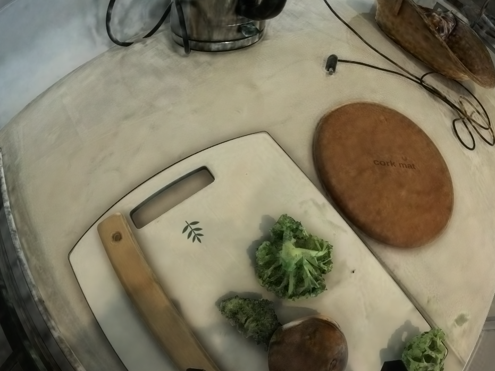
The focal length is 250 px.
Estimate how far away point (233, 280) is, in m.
0.169
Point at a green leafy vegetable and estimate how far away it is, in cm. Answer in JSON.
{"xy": [286, 271], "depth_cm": 15.4}
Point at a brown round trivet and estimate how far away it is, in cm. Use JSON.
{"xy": [383, 203], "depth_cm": 22.2}
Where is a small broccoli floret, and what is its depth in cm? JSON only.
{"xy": [240, 309], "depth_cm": 14.8}
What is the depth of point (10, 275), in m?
0.125
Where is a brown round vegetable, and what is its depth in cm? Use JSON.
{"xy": [302, 362], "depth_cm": 11.2}
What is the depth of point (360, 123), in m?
0.261
